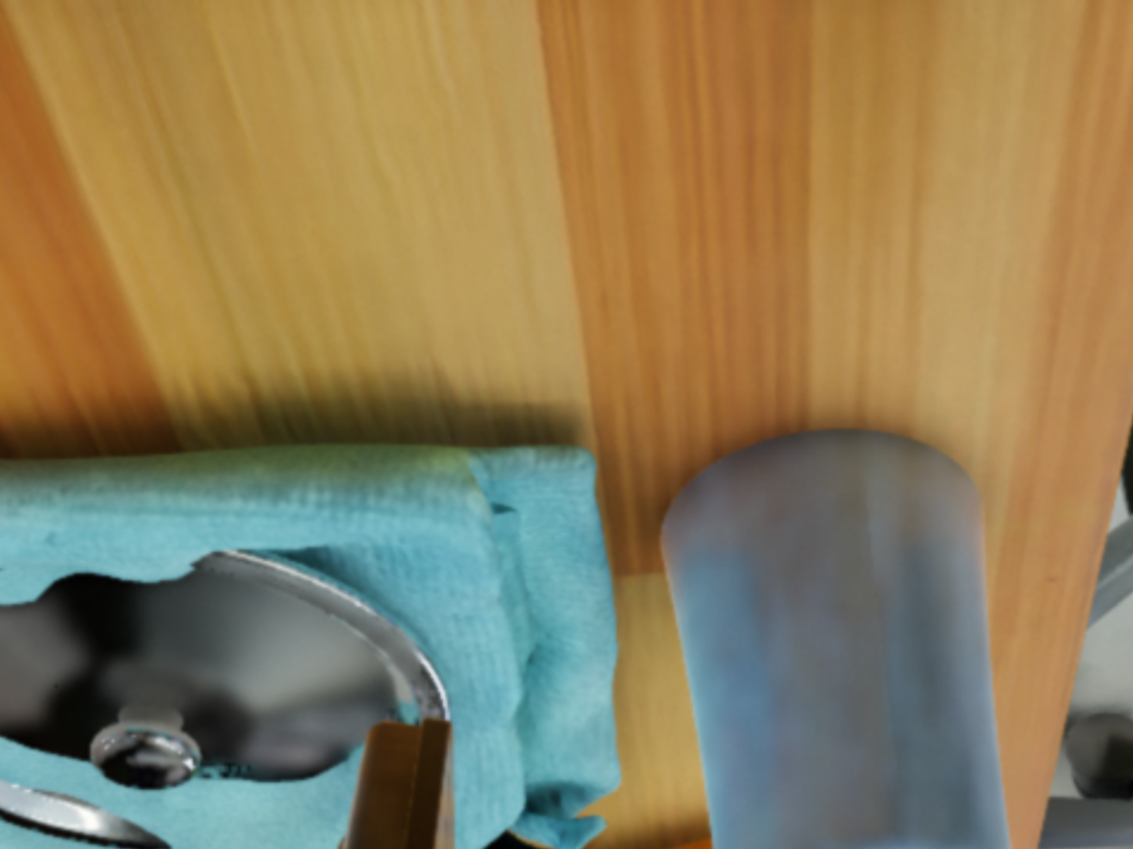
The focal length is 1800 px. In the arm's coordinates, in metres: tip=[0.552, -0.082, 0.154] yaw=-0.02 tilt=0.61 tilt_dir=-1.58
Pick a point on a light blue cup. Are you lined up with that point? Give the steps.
Light blue cup: pixel (841, 533)
Spot straight below the gripper: (771, 173)
Gap right in the picture ≈ 0.014 m
Gap up in the picture ≈ -0.049 m
Picture right, in the arm's axes = (cos(yaw), sin(yaw)) = (cos(-0.02), sin(-0.02)) = (1.000, -0.020)
Picture up, in the arm's axes = (-sin(yaw), cos(yaw)) = (0.020, 1.000)
Move = gap right * picture right + gap up * picture up = 0.014 * (1.000, -0.020) + (-0.049) * (0.020, 1.000) = (0.013, -0.049) m
Goal = tip + move = (0.552, -0.082) + (0.013, -0.049) = (0.565, -0.131) m
Length of the move = sqrt(0.013^2 + (-0.049)^2) = 0.051 m
Lined up (within 0.02 m)? 0.051 >= 0.02, so no
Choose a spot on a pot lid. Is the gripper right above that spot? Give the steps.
Pot lid: pixel (51, 664)
Spot straight below the gripper: (771, 173)
Gap right in the picture ≈ -0.105 m
Gap up in the picture ≈ -0.085 m
Picture right, in the arm's axes = (cos(yaw), sin(yaw)) = (cos(-0.02), sin(-0.02)) = (1.000, -0.020)
Picture up, in the arm's axes = (-sin(yaw), cos(yaw)) = (0.020, 1.000)
Move = gap right * picture right + gap up * picture up = -0.105 * (1.000, -0.020) + (-0.085) * (0.020, 1.000) = (-0.107, -0.083) m
Goal = tip + move = (0.552, -0.082) + (-0.107, -0.083) = (0.445, -0.165) m
Length of the move = sqrt((-0.107)^2 + (-0.083)^2) = 0.135 m
Lined up (within 0.02 m)? 0.135 >= 0.02, so no
